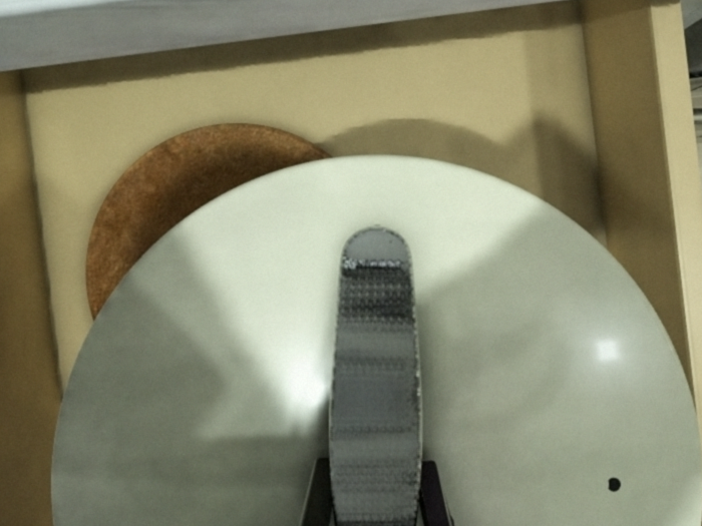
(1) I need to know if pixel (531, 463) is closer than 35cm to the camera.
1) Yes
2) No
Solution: 1
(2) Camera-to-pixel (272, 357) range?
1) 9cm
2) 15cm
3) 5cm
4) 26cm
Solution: 2
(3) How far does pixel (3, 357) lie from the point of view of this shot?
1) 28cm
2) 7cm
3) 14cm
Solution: 1
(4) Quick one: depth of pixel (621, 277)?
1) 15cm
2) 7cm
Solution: 1
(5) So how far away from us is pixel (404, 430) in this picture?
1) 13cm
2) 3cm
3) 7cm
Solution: 1
